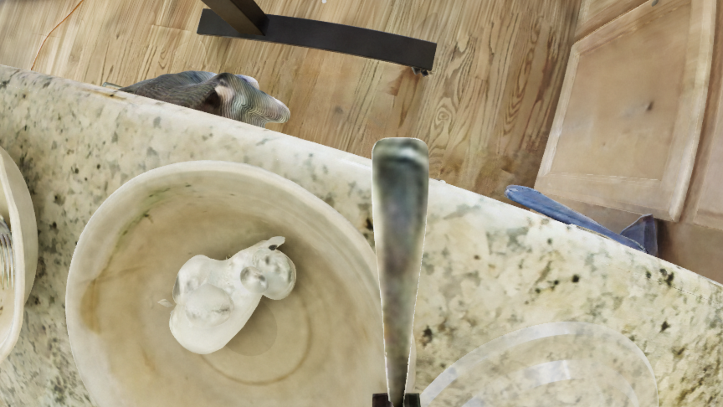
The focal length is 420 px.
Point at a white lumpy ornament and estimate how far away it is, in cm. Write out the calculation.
Pixel: (269, 273)
Endpoints: (203, 255), (251, 314)
Apparent size = √((251 − 203)² + (314 − 255)²) = 76 px
Real size ≈ 4.3 cm
Depth = focal length × real size ÷ apparent size = 420 × 4.3 ÷ 76 = 23.8 cm
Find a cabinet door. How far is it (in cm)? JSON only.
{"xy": [633, 95], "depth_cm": 63.8}
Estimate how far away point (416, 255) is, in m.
0.136
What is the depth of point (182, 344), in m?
0.218
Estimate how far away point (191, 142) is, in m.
0.241
